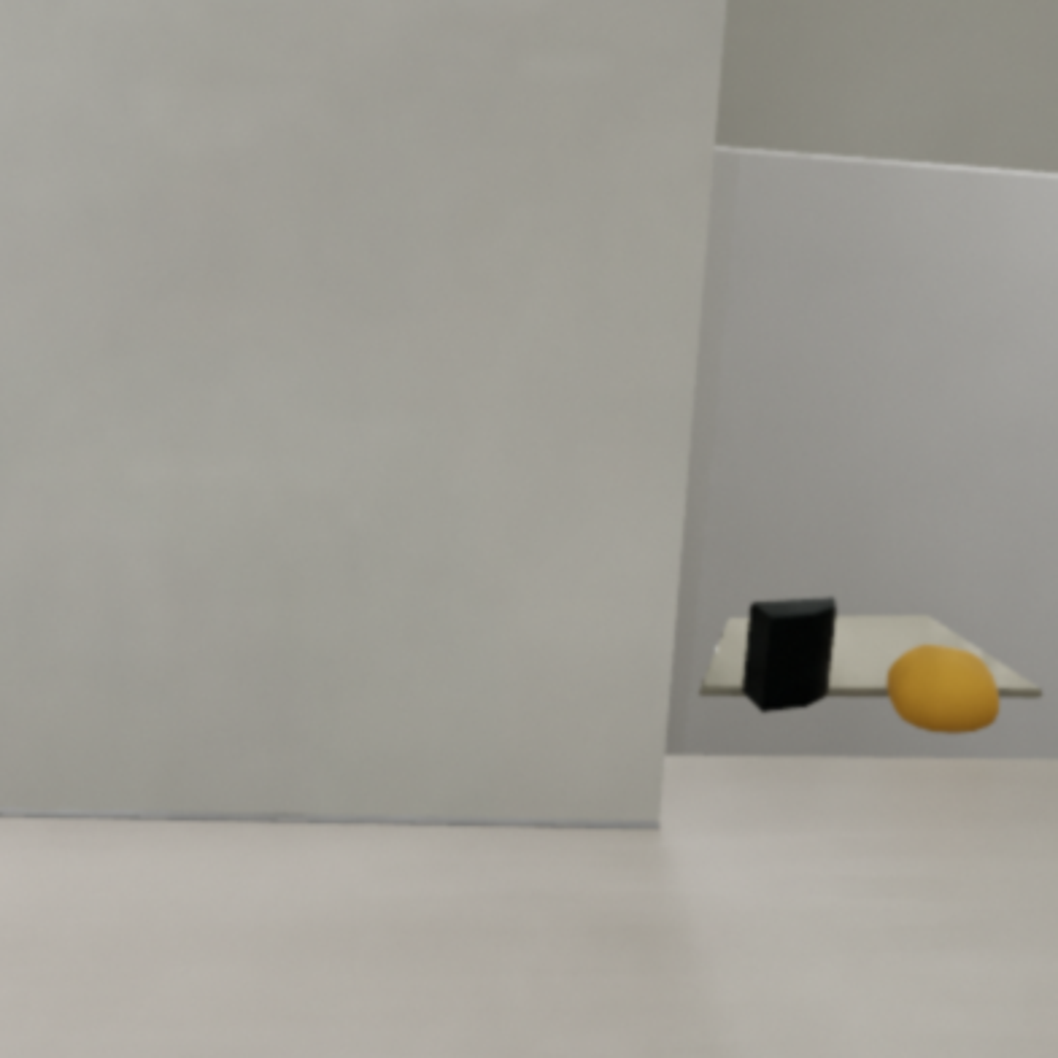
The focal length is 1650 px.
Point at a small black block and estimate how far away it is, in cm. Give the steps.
Location: (805, 632)
Endpoints: (783, 709), (794, 599)
Apparent span = sqrt((794 - 783)^2 + (709 - 599)^2) = 111 px
True span ≈ 2.9 cm
Distance = focal length * true span / apparent span = 1650 * 2.9 / 111 = 43.1 cm
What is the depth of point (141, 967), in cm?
28.1
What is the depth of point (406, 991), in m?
0.280
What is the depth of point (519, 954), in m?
0.296
